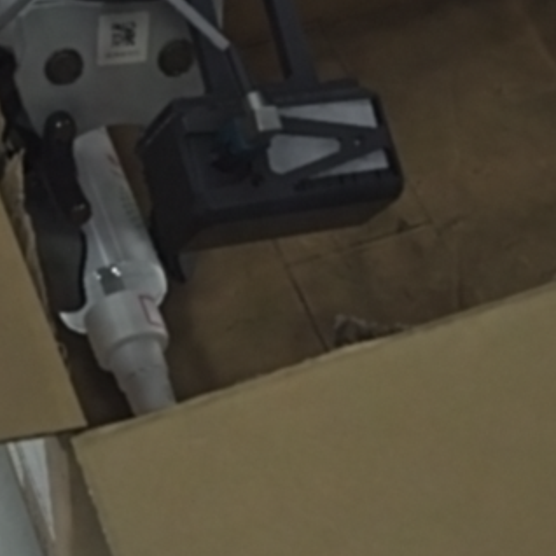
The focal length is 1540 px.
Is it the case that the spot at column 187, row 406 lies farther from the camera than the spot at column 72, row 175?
No.
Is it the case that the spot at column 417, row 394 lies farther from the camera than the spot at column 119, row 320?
No.
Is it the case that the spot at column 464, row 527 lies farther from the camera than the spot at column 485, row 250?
No.
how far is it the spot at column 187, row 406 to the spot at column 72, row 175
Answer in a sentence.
A straight line from the spot at column 187, row 406 to the spot at column 72, row 175 would be 14.2 centimetres long.
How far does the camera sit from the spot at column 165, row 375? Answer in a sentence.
Seen from the camera, the spot at column 165, row 375 lies at a depth of 53.2 centimetres.
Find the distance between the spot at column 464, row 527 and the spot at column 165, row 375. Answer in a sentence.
The direct distance between the spot at column 464, row 527 and the spot at column 165, row 375 works out to 19.1 centimetres.
